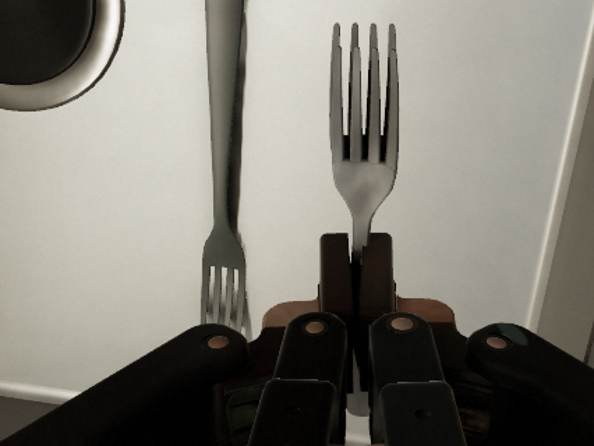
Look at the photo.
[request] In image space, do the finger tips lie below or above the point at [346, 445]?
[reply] The finger tips appear above the point at [346, 445] in the camera image.
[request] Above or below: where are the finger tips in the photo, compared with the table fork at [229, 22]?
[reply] The finger tips appear below the table fork at [229, 22] in the photo.
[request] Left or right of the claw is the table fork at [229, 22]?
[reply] Pretty sure it's left.
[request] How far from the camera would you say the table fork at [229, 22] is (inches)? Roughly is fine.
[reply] Around 14 inches.
